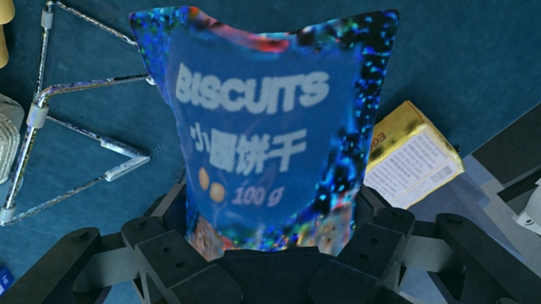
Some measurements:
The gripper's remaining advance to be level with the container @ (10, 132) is 15.4 centimeters.
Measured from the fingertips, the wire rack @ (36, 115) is 15.1 centimeters away.
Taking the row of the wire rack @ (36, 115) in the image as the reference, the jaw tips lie below it.
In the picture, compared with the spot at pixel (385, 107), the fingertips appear lower.
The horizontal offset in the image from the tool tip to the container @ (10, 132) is 27.7 centimeters to the left.
